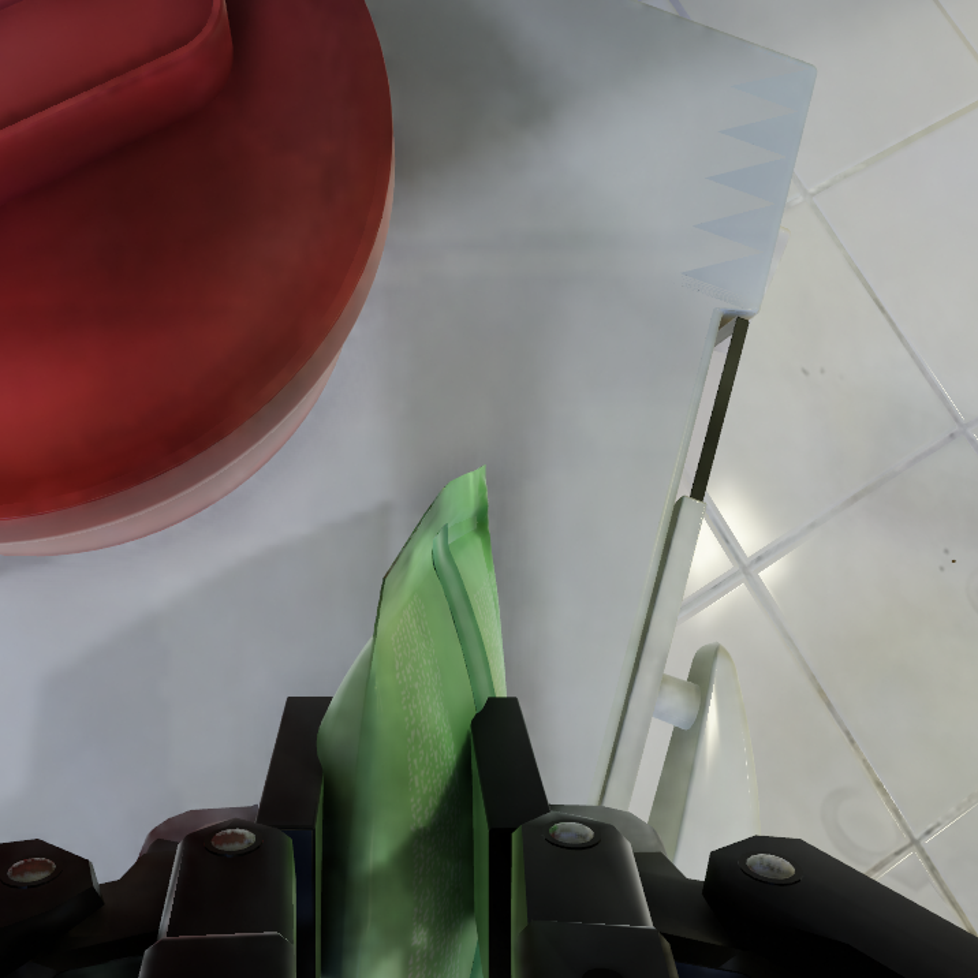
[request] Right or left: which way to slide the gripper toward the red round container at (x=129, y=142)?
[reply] left
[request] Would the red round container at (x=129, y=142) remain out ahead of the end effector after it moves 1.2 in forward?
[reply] no
